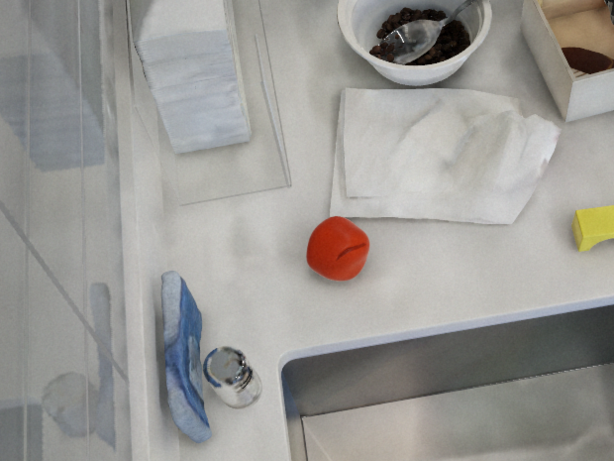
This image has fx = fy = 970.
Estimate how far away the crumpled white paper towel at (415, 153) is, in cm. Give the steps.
Actual span: about 21.1 cm
Edges: (335, 150), (549, 159)
Apparent span = sqrt((549 - 335)^2 + (159 - 150)^2) = 214 px
Distance from the camera = focal length * actual span / apparent span = 970 * 21.1 / 214 = 95.6 cm
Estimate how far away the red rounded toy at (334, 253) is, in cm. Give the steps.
Actual span: about 5.6 cm
Edges: (323, 276), (351, 221)
Apparent span = sqrt((351 - 323)^2 + (276 - 221)^2) = 62 px
Distance from the camera = focal length * actual span / apparent span = 970 * 5.6 / 62 = 87.6 cm
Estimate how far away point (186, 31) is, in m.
0.818
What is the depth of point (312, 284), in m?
0.890
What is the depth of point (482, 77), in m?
1.005
